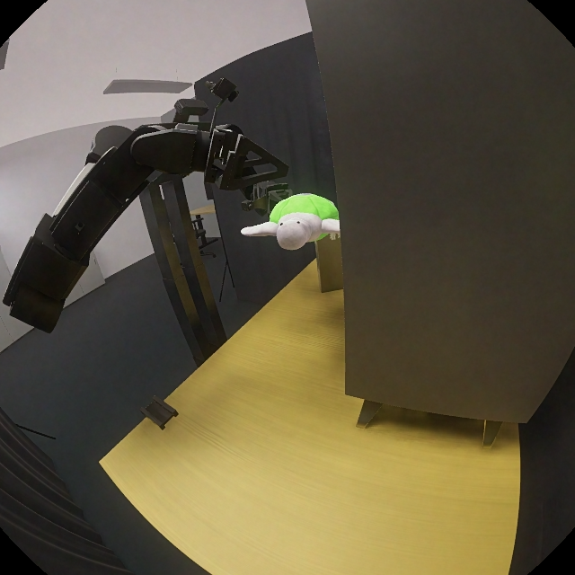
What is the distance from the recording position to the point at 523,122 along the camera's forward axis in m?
0.12

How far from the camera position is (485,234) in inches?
7.51

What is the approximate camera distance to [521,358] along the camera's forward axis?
0.697 ft

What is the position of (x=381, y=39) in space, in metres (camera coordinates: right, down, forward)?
(0.086, -0.227, 0.147)

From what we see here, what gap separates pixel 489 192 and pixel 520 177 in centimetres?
3.8

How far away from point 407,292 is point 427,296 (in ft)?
0.07

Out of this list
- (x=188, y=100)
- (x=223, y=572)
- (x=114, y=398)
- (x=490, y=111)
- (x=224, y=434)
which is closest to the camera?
(x=490, y=111)

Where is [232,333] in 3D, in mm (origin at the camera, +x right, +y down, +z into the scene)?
(-459, 384, 2087)

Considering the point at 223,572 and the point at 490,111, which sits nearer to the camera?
the point at 490,111

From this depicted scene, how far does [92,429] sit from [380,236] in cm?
200.0

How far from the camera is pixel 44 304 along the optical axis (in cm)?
27.4

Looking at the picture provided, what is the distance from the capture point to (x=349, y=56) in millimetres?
170

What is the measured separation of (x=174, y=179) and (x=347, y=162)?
67.6cm

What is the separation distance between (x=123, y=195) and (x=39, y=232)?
0.14 meters

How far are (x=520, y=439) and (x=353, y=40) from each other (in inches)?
33.47

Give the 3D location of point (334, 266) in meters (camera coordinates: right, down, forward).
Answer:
(0.168, -0.075, 0.906)

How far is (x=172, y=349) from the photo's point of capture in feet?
6.50

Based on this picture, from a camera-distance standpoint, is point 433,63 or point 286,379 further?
point 286,379

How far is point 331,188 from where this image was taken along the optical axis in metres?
1.56

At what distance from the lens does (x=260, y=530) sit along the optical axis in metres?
0.28

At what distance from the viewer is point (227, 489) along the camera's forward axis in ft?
1.16

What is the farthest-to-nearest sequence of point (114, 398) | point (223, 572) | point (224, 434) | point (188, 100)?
point (114, 398) → point (188, 100) → point (224, 434) → point (223, 572)

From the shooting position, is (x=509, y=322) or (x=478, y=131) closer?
(x=478, y=131)
